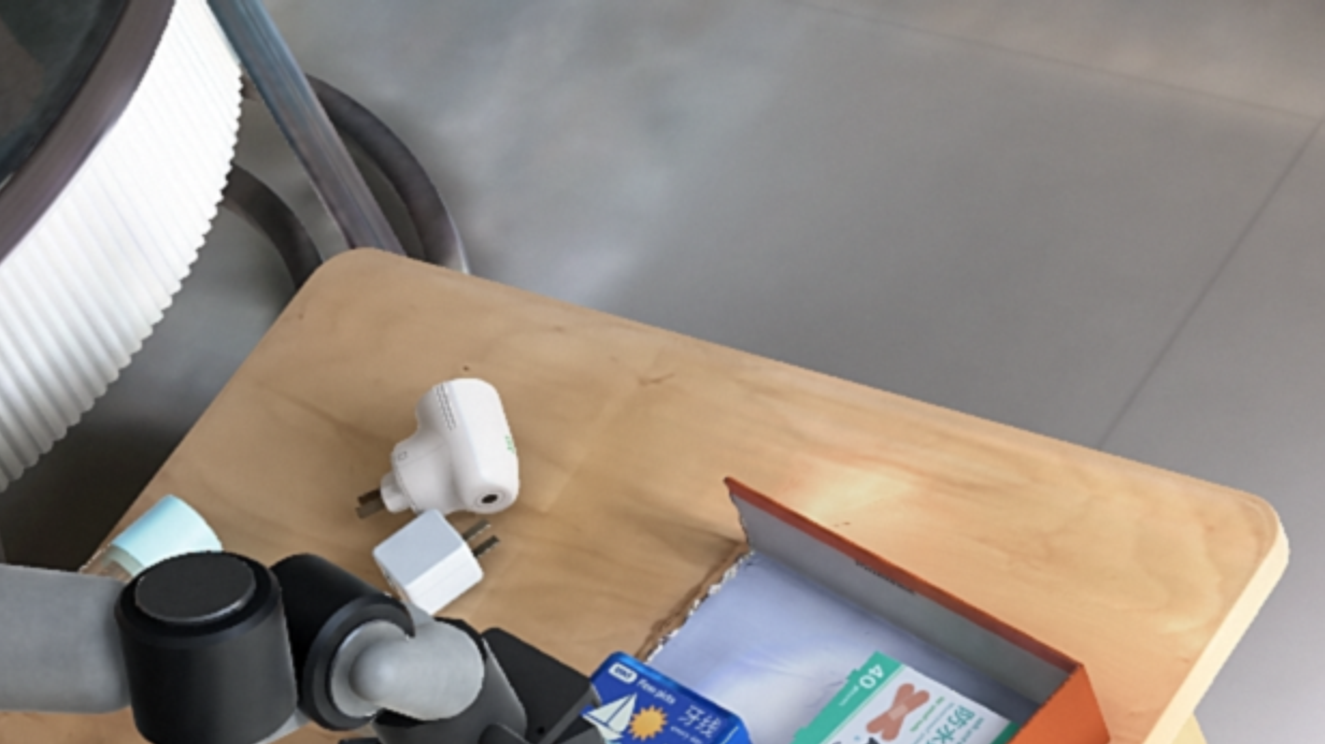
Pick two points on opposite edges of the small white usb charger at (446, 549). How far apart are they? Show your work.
Real size ≈ 5.4 cm
Edge pixels: (394, 587), (488, 520)
Apparent size = √((488 − 394)² + (587 − 520)²) = 115 px
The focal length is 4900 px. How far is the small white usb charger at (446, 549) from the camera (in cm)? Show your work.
Depth = focal length × real size ÷ apparent size = 4900 × 5.4 ÷ 115 = 230.1 cm
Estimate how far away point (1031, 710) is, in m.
2.130
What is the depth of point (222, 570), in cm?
187.1
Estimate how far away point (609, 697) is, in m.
2.182
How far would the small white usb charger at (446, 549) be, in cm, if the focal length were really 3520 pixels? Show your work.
Depth = focal length × real size ÷ apparent size = 3520 × 5.4 ÷ 115 = 165.3 cm
